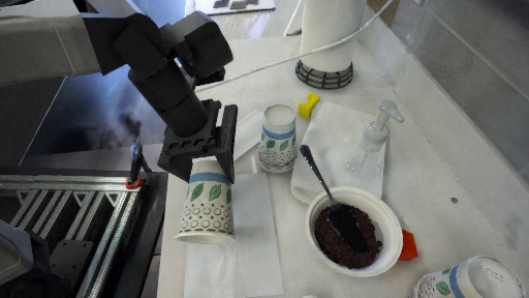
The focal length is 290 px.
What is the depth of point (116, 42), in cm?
26.6
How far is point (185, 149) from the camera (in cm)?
39.7
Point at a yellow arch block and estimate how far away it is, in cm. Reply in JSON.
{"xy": [311, 103], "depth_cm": 70.3}
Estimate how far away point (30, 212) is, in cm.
61.2
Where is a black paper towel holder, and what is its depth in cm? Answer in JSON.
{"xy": [306, 77], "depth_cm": 79.2}
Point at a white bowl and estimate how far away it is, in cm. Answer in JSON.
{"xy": [348, 195], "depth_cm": 51.5}
